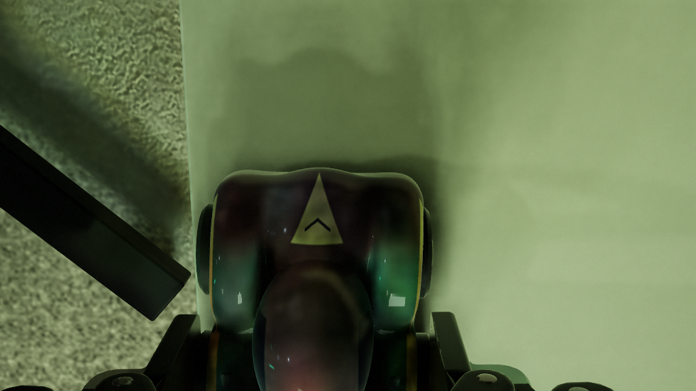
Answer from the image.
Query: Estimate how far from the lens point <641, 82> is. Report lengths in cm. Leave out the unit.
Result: 19.8
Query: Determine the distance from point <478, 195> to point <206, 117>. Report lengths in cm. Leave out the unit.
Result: 7.9
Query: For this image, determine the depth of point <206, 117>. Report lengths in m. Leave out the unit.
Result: 0.202
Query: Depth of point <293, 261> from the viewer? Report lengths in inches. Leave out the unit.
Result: 7.0
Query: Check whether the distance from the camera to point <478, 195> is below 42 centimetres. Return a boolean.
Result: true
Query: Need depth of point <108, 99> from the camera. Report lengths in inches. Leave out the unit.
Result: 37.2
